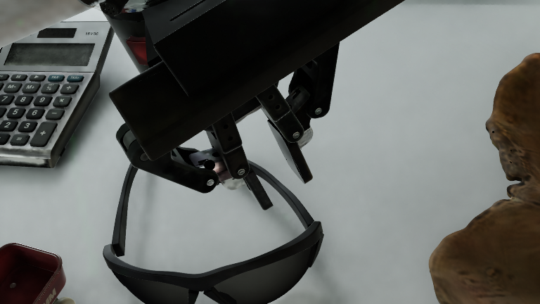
Prompt: Which one is more distant from the lens: the black sunglasses at pixel (x=295, y=256) or the spot at (x=15, y=214)?
Response: The spot at (x=15, y=214)

Prompt: Q: distance between the spot at (x=15, y=214) and the black sunglasses at pixel (x=295, y=256)?
Response: ~23.2 centimetres

Prompt: If I'm looking through this camera, how far away is the spot at (x=418, y=231)?
Response: ~53.5 centimetres

Prompt: Calculate the distance from the spot at (x=472, y=136) to the spot at (x=7, y=238).
Response: ~32.9 centimetres

Prompt: Distance of the spot at (x=472, y=136) from the lens?
Response: ~58.1 centimetres

Prompt: Could you check if the spot at (x=7, y=238) is closer to the camera than 110 centimetres?
Response: Yes

Prompt: Tell me how far into the scene the spot at (x=491, y=290) sits, measured from the camera.
Response: ~45.4 centimetres

Prompt: I'm wondering how far the spot at (x=418, y=231) is from the spot at (x=91, y=174).
Response: ~24.7 centimetres

